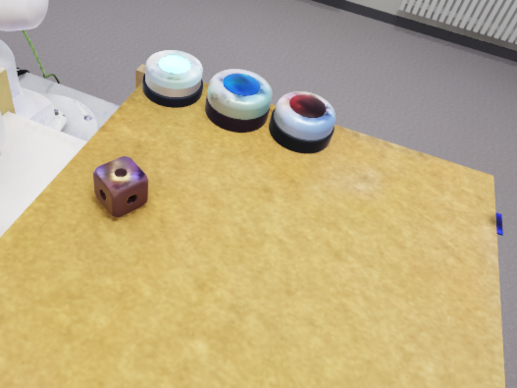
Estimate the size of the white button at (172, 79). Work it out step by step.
Actual size ≈ 6.9 cm
Edges: (142, 79), (201, 79)
Size in pixels = 201 - 142 = 59 px
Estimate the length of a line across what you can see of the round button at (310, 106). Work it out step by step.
Actual size ≈ 3.8 cm
Edges: (290, 101), (325, 110)
Size in pixels = sqrt((325 - 290)^2 + (110 - 101)^2) = 36 px
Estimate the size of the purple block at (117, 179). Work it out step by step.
Actual size ≈ 4.7 cm
Edges: (109, 162), (133, 210)
Size in pixels = sqrt((133 - 109)^2 + (210 - 162)^2) = 54 px
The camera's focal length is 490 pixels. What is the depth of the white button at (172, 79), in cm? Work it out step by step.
Distance = focal length * actual size / size in pixels = 490 * 6.9 / 59 = 57.3 cm
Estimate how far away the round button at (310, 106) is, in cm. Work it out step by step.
Distance = focal length * actual size / size in pixels = 490 * 3.8 / 36 = 51.7 cm
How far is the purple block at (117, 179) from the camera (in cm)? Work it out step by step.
Distance = focal length * actual size / size in pixels = 490 * 4.7 / 54 = 42.6 cm
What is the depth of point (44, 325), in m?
0.35
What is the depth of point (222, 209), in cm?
45.4
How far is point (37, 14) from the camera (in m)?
0.81
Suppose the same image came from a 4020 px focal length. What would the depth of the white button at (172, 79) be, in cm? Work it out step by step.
Distance = focal length * actual size / size in pixels = 4020 * 6.9 / 59 = 470.1 cm
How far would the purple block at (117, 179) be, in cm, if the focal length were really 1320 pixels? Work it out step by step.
Distance = focal length * actual size / size in pixels = 1320 * 4.7 / 54 = 114.9 cm
